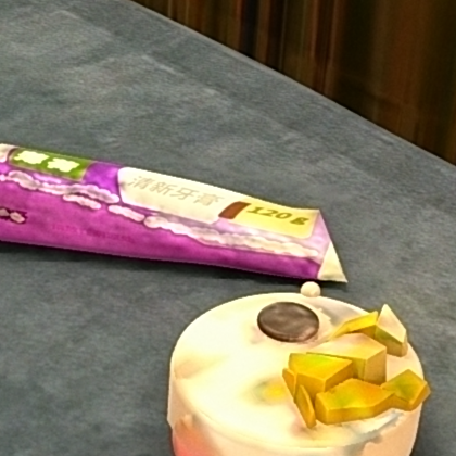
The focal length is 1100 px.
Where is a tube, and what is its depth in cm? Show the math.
Position in the image: (92, 190)
Endpoints: (167, 260), (178, 178)
Size in pixels = √((178 − 167)² + (260 − 178)²) = 83 px
True size ≈ 3.1 cm
Depth = focal length × true size ÷ size in pixels = 1100 × 3.1 ÷ 83 = 41.1 cm
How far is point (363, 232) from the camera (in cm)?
43.6
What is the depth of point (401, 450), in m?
0.30
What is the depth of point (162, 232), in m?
0.39
